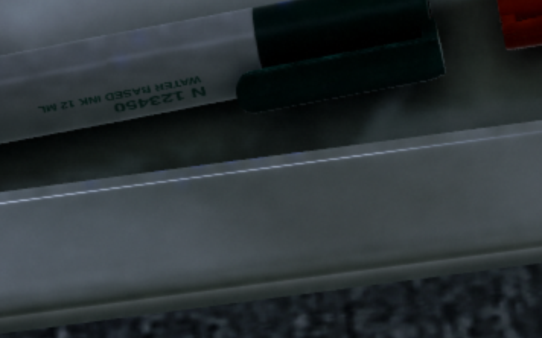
Query: The spot at x=433, y=280 vs the spot at x=455, y=25: is the first one farther from the camera? Reply YES or NO.
Result: YES
Query: The spot at x=420, y=314 vs the spot at x=375, y=14: is the first one farther from the camera? Reply YES or NO.
Result: YES
Query: Work out how far the spot at x=420, y=314 is from the spot at x=375, y=14. Round it. Reply in plain English.
Result: Straight line: 27 inches.
Query: Please report the distance between the lens and the marker at x=197, y=46. Round it. Reply in plain English.
Result: It's 33 inches away.
